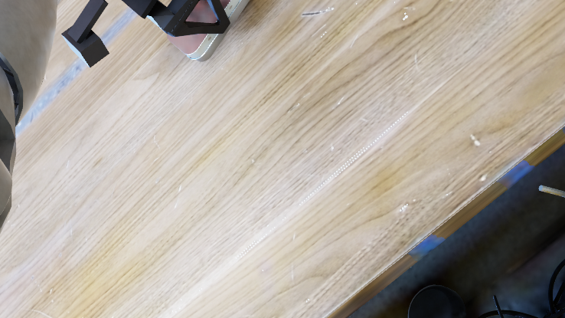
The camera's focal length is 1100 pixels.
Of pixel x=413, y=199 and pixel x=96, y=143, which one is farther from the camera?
Pixel x=96, y=143

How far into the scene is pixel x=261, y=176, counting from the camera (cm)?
106.3 centimetres

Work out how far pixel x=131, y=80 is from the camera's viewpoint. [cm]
122.3 centimetres

